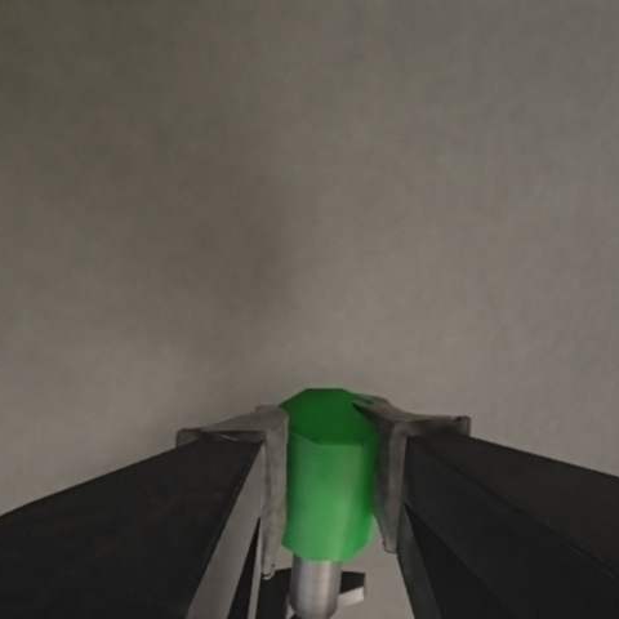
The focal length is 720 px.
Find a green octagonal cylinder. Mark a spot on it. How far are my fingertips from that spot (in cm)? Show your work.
Where the fingertips would meet: at (321, 430), depth: about 11.1 cm
Green octagonal cylinder: at (314, 490), depth: about 10.0 cm
Forward = object depth - fingertip depth = 10.0 - 11.1 = -1.1 cm
Right of the fingertips: about -0.2 cm
Down from the fingertips: about 0.6 cm
Straight-line distance = sqrt(forward^2 + right^2 + down^2) = sqrt((-1.1)^2 + (-0.2)^2 + 0.6^2) = 1.3 cm
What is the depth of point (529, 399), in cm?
15.8
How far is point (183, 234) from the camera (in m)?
0.12
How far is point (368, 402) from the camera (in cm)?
10.6
